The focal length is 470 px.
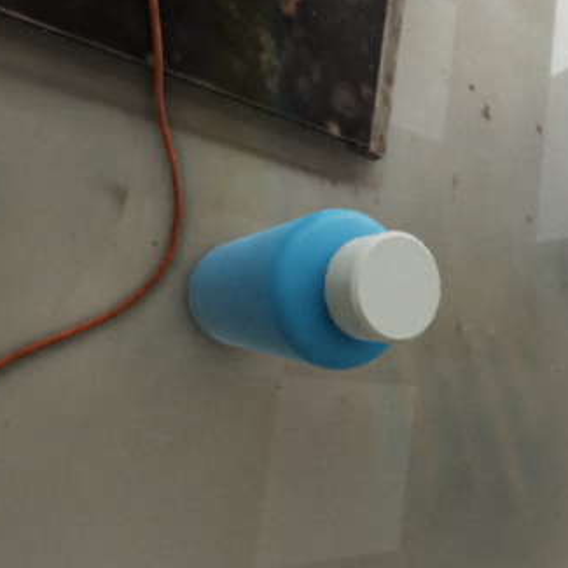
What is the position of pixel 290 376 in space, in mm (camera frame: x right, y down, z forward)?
(10, 112, 554)

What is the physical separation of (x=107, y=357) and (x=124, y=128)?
230 millimetres

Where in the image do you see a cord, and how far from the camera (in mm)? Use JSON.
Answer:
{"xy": [163, 266], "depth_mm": 487}

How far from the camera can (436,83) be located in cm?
66.7

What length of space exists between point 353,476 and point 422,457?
11.4cm

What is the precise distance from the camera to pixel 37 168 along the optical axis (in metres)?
0.453

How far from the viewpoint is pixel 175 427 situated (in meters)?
0.496

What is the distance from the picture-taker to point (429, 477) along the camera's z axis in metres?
0.640

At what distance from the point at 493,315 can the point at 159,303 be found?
0.500 meters

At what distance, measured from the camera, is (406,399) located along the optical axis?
0.626 meters

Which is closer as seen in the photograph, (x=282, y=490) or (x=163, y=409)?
(x=163, y=409)

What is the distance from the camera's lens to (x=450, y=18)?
26.87 inches

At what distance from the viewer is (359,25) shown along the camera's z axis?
0.581 meters

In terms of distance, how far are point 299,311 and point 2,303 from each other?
11.75 inches

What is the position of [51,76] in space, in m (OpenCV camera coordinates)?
(-0.216, -0.194, 0.462)

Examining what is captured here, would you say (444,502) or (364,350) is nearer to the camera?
(364,350)

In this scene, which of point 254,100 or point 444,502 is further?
point 444,502

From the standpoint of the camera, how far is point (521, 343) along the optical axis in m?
0.728
